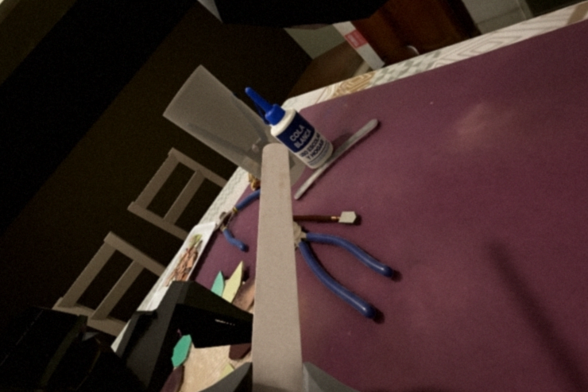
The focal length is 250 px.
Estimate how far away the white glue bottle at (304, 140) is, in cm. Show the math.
Real span ≈ 10.1 cm
Edge pixels: (281, 120), (326, 159)
Span in the image = sqrt((326 - 281)^2 + (159 - 120)^2) = 60 px
Distance from the camera = focal length * real span / span in the image = 250 * 10.1 / 60 = 42.1 cm
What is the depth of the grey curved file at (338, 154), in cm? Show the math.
Real span ≈ 18.1 cm
Edge pixels: (294, 196), (377, 119)
Span in the image = sqrt((377 - 294)^2 + (196 - 119)^2) = 113 px
Distance from the camera = focal length * real span / span in the image = 250 * 18.1 / 113 = 40.0 cm
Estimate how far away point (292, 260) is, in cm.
12.7
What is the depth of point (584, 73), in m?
0.21
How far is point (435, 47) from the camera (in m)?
1.49
